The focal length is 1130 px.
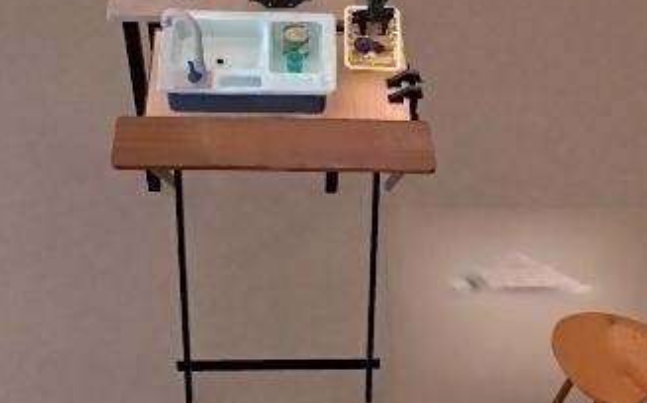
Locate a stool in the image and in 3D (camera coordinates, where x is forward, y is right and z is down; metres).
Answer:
[612,356], at (2.520, 0.655, 0.354)

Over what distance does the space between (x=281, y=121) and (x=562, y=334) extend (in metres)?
0.806

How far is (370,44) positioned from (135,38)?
0.649m

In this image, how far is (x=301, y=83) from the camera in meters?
2.510

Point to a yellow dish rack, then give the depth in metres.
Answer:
(380, 66), 2.648 metres

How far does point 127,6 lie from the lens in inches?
111.08

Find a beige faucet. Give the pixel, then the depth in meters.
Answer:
(167, 20), 2.417 meters

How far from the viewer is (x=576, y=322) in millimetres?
2578

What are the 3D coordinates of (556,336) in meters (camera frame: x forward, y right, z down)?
(2.553, 0.534, 0.311)

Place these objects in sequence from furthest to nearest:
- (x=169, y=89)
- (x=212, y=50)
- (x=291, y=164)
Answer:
1. (x=212, y=50)
2. (x=169, y=89)
3. (x=291, y=164)

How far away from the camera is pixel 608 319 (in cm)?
258.6

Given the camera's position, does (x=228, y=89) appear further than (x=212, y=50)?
No

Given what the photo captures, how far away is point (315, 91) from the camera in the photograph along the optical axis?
250.5 centimetres

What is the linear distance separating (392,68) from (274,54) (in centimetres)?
27.8

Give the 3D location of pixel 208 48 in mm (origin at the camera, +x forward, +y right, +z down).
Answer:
(2670, -265, -356)

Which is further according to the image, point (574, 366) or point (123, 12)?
point (123, 12)

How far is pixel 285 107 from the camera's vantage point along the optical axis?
254.5cm

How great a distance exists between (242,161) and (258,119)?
0.123m

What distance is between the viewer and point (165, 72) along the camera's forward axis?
2531 mm

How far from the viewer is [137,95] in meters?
3.100
